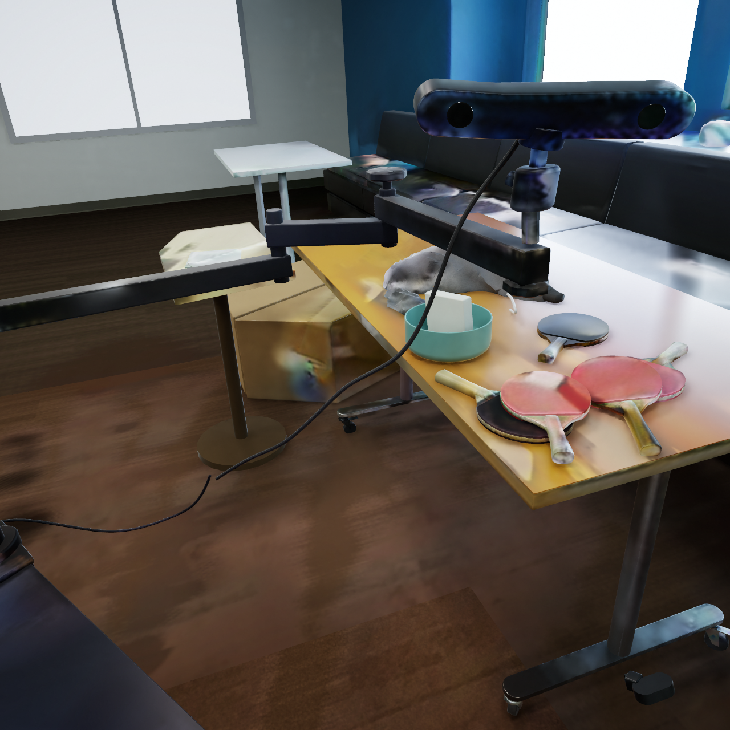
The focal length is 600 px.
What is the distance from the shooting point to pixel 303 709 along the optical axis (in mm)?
1333

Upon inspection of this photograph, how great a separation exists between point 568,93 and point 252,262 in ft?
1.276

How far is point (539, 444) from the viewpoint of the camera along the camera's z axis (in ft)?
2.953

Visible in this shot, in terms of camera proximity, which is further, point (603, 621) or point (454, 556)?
point (454, 556)

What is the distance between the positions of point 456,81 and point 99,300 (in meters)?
0.407

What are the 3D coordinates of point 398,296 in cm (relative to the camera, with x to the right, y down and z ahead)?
(8.3, -16.7, 144.9)

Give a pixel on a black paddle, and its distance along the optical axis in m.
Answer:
(525, 430), 0.912 m

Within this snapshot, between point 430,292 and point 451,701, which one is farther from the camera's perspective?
point 451,701

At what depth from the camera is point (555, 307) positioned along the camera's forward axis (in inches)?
54.81

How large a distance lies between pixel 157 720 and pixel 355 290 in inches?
47.33

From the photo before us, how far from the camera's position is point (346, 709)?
4.364 ft

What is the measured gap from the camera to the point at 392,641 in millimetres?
1482

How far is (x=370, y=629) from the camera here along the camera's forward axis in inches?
59.62

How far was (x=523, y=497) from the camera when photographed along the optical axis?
0.829m

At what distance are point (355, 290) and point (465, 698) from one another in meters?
1.007

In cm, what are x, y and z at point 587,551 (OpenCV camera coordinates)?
(64.2, 54.0, 172.0)

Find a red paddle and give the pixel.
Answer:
(612, 382)

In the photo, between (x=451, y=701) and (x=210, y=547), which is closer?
(x=451, y=701)

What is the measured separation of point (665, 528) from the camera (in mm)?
1791
